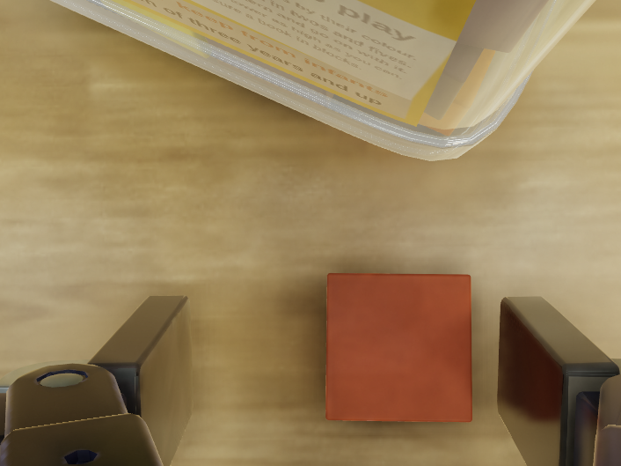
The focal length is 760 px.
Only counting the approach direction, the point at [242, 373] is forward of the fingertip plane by 0.8 in.
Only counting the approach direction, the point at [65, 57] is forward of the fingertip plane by 1.5 in.
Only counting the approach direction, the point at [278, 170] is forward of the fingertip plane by 1.2 in.
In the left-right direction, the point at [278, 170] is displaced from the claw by 0.5 in to the left.
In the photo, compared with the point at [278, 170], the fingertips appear lower.
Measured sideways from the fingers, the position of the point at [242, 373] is 0.8 in to the left.
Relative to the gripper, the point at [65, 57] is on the left.
